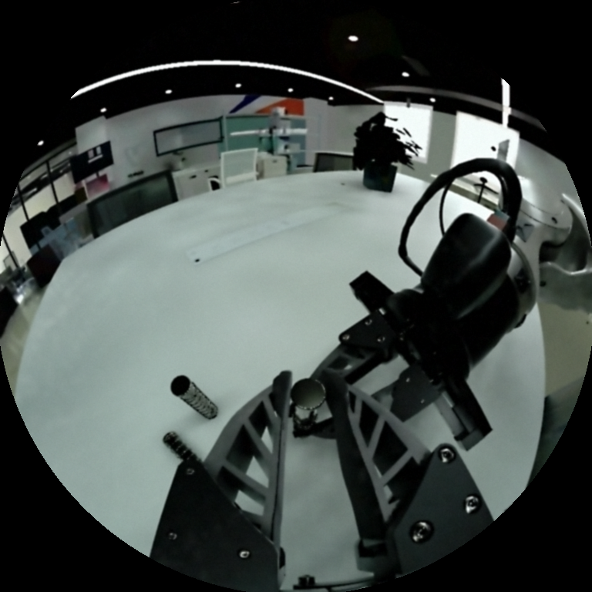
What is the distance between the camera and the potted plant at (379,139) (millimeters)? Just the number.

551

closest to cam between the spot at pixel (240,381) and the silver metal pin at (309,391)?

silver metal pin at (309,391)

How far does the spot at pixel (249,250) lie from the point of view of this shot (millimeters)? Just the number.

359

